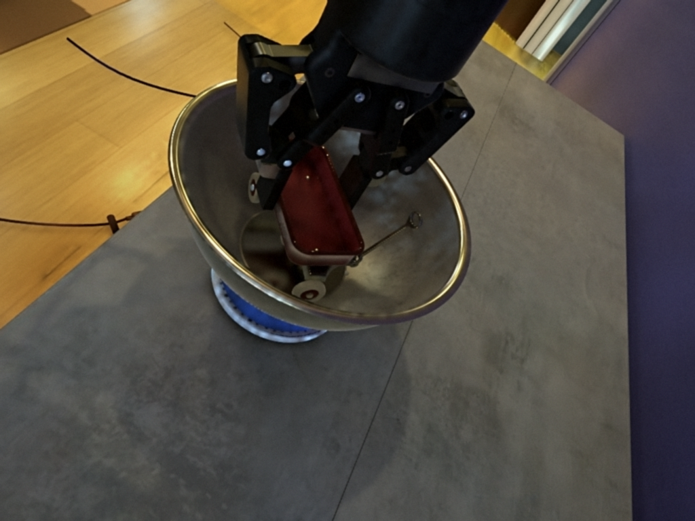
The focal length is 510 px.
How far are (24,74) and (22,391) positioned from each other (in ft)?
4.78

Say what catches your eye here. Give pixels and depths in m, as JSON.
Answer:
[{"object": "red toy wagon", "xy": [307, 235], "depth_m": 0.330}]

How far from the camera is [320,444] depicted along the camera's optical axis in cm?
33.1

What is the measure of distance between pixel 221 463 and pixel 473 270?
11.80 inches

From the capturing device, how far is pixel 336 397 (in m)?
0.35

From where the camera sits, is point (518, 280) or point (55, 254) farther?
point (55, 254)

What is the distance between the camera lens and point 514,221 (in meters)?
0.58

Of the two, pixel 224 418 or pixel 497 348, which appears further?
pixel 497 348

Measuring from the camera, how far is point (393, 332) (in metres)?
0.41

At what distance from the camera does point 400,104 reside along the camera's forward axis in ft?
0.89

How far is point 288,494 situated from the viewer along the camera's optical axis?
30.4 cm

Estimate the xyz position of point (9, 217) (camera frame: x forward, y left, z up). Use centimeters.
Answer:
(114.6, 75.6, 9.6)

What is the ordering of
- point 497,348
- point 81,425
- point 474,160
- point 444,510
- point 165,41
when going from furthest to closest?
point 165,41, point 474,160, point 497,348, point 444,510, point 81,425

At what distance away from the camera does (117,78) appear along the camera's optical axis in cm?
154.9

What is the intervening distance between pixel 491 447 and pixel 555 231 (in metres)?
0.31

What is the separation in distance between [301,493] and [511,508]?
15.6 cm

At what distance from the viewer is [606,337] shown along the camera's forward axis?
52.3 cm

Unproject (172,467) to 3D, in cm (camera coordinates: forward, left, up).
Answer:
(28.7, 9.8, -11.6)
